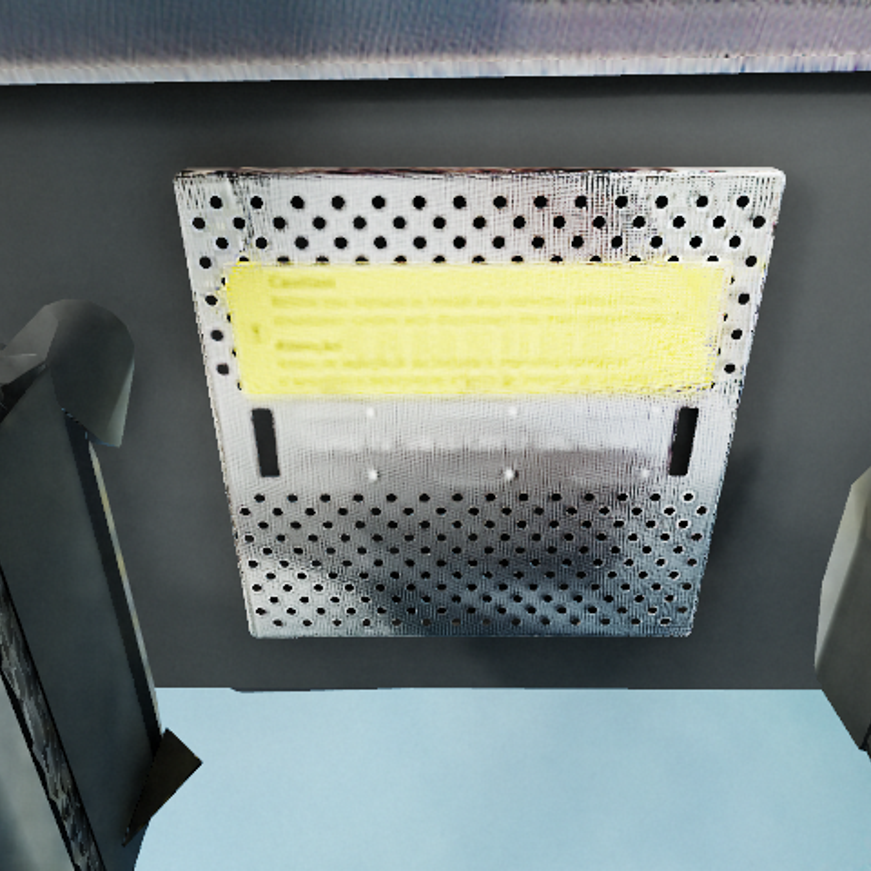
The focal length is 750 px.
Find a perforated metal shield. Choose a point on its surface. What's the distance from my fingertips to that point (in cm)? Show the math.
Where the fingertips would meet: at (491, 484), depth ≈ 10.5 cm
Perforated metal shield: at (596, 403), depth ≈ 11.1 cm
Ahead = object depth − fingertip depth = 11.1 − 10.5 = 0.6 cm
Right of the fingertips ≈ 1.6 cm
Down from the fingertips ≈ -1.1 cm
Straight-line distance = √(ahead² + right² + down²) = √(0.6² + 1.6² + (-1.1)²) = 2.0 cm
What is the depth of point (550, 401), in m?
0.110
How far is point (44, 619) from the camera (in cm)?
6.6
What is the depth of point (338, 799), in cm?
82.8
